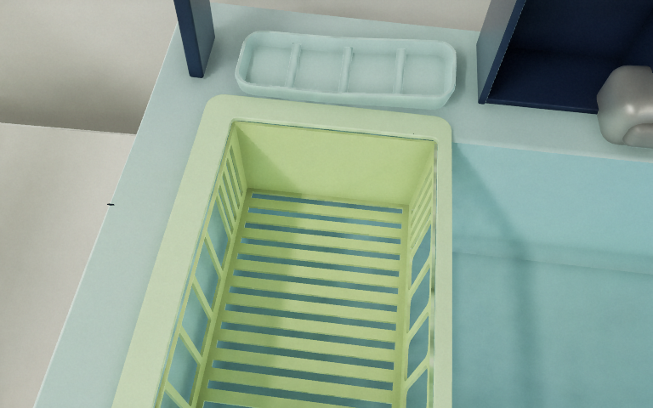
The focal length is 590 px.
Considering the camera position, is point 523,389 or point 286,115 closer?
point 286,115

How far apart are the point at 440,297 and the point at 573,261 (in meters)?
0.166

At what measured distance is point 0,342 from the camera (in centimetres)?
34.4

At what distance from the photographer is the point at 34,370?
337 mm

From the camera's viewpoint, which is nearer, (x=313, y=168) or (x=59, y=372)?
(x=59, y=372)

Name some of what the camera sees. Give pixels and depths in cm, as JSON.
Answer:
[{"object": "toy dish rack", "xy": [360, 172], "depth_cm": 32.6}]

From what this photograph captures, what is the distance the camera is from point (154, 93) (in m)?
0.311

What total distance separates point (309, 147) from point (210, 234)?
0.069m

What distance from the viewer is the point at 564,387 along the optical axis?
336 millimetres

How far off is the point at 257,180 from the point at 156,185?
0.072 metres

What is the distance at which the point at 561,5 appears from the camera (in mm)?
310

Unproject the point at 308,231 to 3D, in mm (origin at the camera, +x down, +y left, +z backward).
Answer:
(18, 12, -381)

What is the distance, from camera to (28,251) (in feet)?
1.233

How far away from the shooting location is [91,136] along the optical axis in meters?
0.426

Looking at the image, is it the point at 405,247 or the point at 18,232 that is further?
the point at 18,232

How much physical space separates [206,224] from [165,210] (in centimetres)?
2.1

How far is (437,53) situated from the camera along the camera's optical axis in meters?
0.327

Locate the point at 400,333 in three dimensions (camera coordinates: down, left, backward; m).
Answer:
(0.067, -0.038, -0.303)
